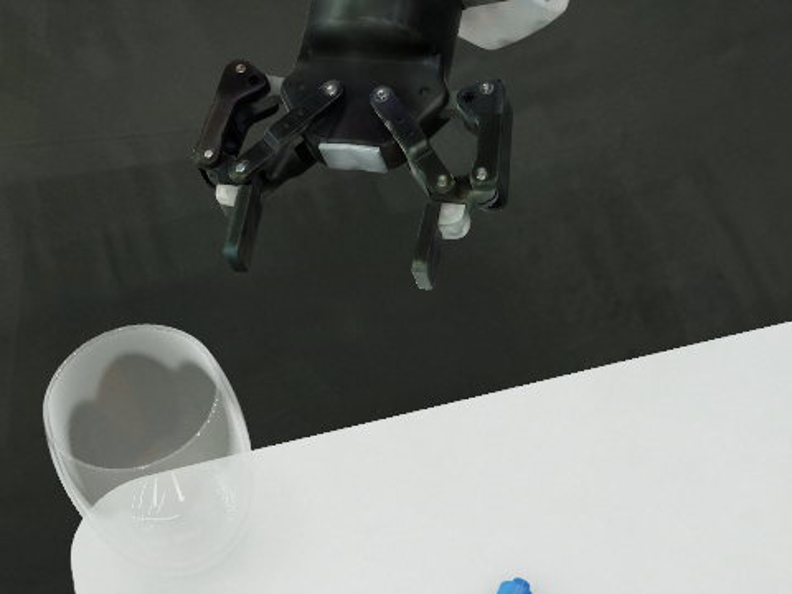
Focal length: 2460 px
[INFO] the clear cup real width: 8.7 cm
